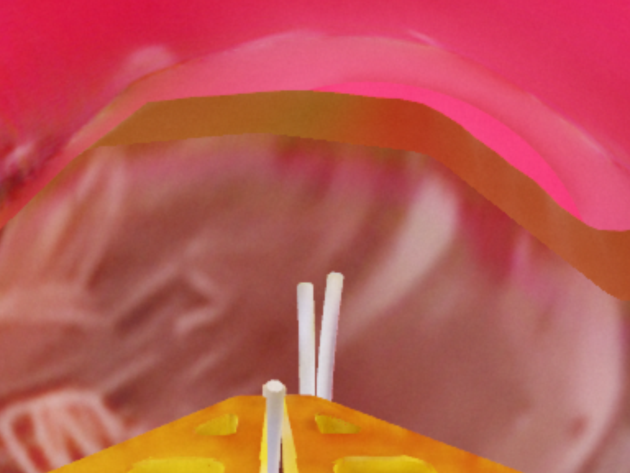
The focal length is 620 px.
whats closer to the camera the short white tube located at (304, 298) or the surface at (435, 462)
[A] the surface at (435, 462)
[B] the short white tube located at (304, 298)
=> [A]
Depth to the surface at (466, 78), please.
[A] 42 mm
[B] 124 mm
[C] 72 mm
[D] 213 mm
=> [D]
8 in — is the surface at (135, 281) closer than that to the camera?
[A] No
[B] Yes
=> [B]
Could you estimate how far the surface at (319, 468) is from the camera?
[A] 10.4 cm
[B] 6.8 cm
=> [B]
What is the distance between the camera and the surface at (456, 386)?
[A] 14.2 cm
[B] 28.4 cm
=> [A]
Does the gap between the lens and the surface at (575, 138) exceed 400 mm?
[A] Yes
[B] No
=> [B]
